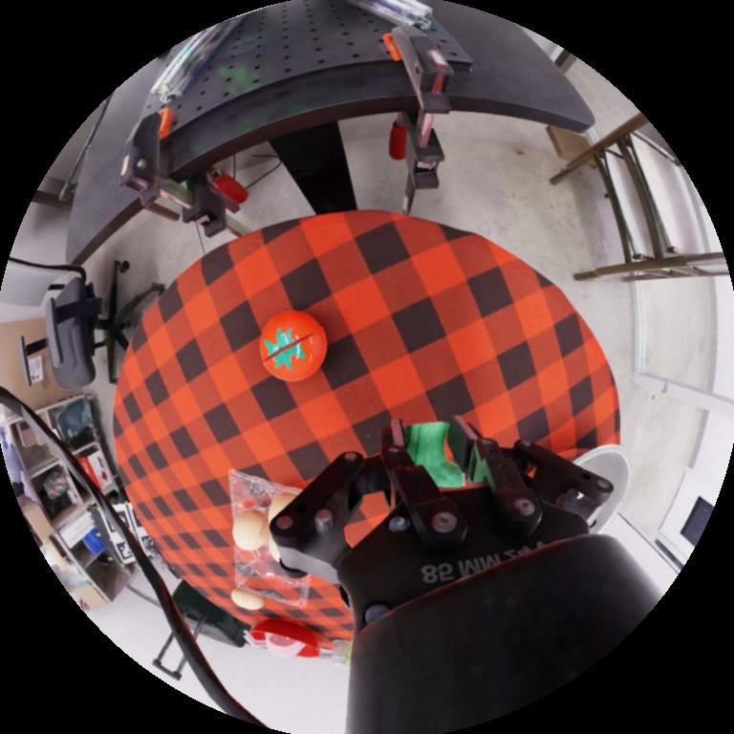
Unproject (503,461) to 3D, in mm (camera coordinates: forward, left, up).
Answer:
(91, -56, -39)

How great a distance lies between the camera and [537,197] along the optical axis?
0.826 meters

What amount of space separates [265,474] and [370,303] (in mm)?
223

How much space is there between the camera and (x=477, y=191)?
2.783ft

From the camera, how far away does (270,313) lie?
0.235 metres

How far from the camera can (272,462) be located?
26.3cm

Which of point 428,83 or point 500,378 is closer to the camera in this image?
point 428,83

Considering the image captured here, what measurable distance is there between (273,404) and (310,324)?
0.103 metres

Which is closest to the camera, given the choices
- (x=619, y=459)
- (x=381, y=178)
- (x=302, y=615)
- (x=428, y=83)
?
(x=428, y=83)

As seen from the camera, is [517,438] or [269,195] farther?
[269,195]

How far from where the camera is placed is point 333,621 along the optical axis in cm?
33.1

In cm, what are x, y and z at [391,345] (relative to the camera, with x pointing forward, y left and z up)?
(23.6, -2.2, 2.0)

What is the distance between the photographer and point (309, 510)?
7.6 cm

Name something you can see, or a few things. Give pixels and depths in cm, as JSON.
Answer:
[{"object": "red tomato", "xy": [288, 325], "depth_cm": 19.2}, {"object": "red bowl", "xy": [297, 632], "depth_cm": 30.4}]

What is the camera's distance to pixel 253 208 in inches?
35.54

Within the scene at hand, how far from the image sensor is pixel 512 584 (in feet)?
0.082

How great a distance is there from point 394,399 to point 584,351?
233mm

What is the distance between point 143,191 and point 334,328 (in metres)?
0.206
